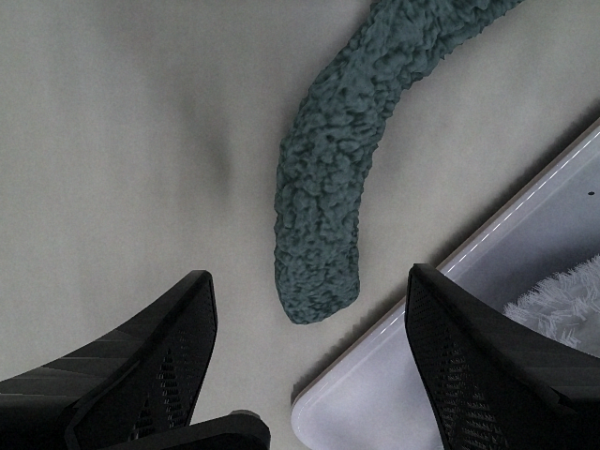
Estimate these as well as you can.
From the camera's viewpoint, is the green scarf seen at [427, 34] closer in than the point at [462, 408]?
No.

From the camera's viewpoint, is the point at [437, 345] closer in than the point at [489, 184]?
Yes.

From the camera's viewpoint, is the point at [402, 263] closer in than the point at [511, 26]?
No.

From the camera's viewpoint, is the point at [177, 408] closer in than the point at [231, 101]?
Yes.

